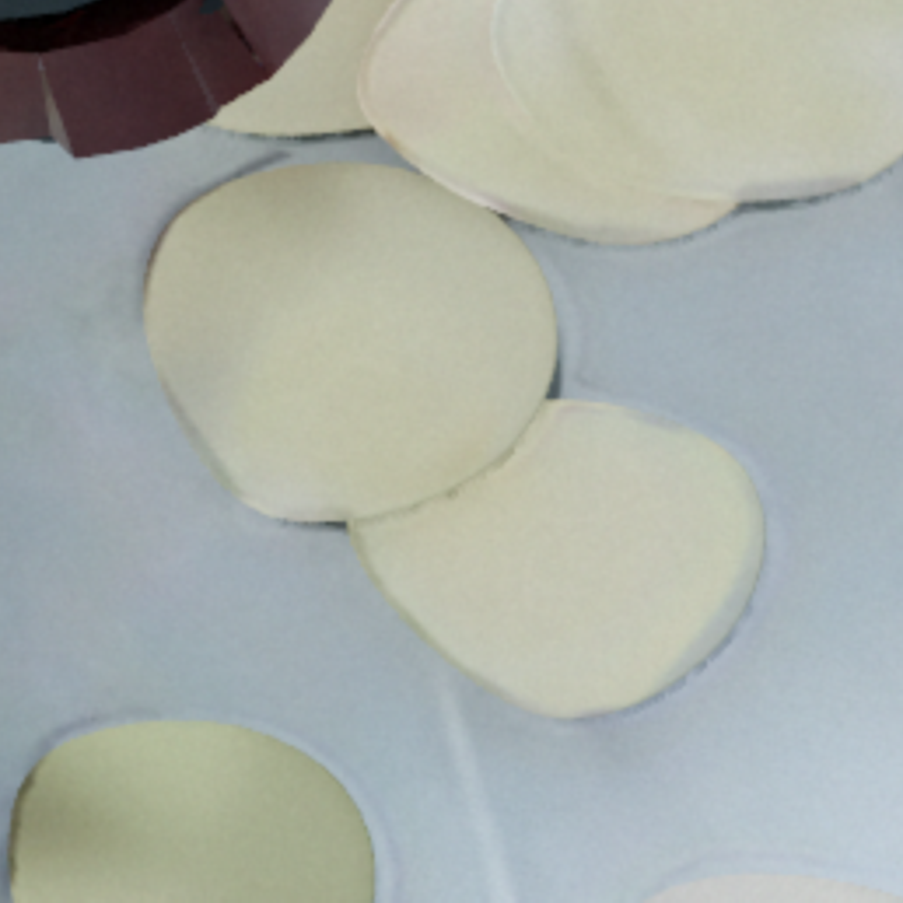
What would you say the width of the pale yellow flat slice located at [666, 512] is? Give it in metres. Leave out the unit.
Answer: 0.06
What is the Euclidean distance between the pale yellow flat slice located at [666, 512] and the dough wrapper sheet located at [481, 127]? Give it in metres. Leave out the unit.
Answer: 0.07
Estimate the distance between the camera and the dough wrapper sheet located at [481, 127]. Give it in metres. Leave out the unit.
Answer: 1.34
